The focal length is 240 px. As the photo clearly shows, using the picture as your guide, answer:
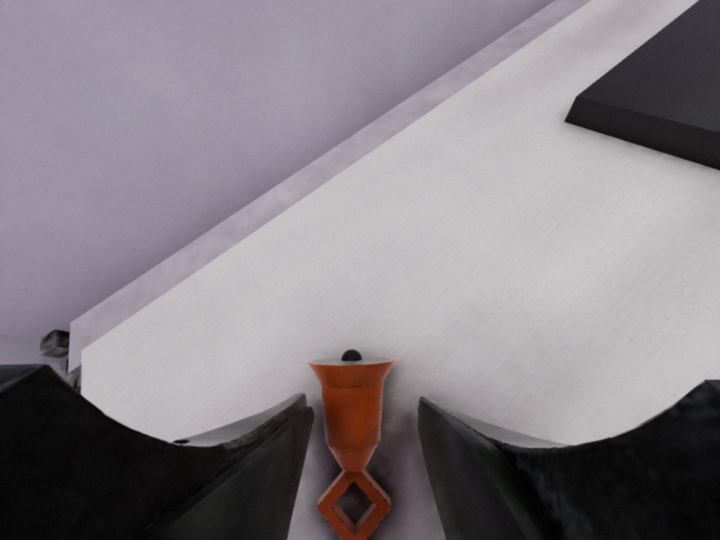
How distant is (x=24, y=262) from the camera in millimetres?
179

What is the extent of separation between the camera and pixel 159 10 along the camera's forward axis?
0.462 ft

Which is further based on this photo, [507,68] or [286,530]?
[507,68]

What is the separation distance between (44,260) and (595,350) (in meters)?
0.369

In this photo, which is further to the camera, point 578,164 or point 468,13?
point 468,13

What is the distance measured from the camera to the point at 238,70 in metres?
0.178

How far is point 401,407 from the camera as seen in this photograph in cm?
13.2

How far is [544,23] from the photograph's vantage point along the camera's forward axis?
29.0 centimetres

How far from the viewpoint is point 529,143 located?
203 mm

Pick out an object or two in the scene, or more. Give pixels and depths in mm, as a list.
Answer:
- bell (352, 386): 110 mm

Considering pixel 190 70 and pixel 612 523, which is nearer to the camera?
pixel 612 523

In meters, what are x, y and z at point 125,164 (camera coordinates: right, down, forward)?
(-0.170, -0.076, 0.176)

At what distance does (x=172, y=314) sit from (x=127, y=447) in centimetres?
21.2

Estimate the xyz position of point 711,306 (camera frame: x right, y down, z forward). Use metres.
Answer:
(0.177, 0.018, 0.123)

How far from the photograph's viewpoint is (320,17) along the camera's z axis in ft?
0.608

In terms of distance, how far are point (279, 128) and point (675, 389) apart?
304 millimetres

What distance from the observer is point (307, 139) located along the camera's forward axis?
242 millimetres

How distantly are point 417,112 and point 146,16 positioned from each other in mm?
221
